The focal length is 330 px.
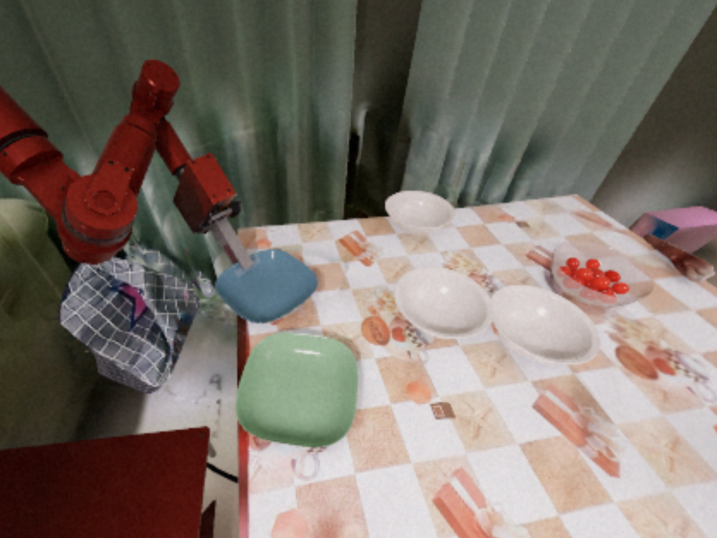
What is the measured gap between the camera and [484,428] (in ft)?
1.413

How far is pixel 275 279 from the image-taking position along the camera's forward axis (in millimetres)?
567

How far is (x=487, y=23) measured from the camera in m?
0.862

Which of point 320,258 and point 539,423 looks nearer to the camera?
point 539,423

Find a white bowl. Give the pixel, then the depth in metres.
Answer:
[537, 320], 0.556 metres

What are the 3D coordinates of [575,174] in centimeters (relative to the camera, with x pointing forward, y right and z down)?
(123.9, 69.1, -32.1)

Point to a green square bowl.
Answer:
[293, 368]

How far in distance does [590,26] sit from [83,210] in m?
1.228

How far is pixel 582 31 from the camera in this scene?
3.188 feet

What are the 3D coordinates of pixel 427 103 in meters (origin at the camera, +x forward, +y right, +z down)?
(0.978, 0.173, -0.473)

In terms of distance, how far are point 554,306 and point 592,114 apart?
883mm

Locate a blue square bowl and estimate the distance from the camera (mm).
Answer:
(270, 301), 529 mm

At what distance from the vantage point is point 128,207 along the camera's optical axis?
1.031 feet

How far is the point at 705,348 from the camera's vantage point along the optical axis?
0.568 metres

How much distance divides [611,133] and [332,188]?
0.925m

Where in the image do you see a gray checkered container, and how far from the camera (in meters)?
(155, 329), 0.937 meters

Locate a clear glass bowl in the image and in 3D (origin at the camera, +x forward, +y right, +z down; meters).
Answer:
(611, 262), at (0.641, 0.410, -0.014)

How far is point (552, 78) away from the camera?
3.193 ft

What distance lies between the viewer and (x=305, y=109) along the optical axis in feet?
2.782

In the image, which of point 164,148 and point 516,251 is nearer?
point 164,148

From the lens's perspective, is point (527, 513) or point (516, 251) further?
point (516, 251)

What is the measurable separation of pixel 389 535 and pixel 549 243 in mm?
598
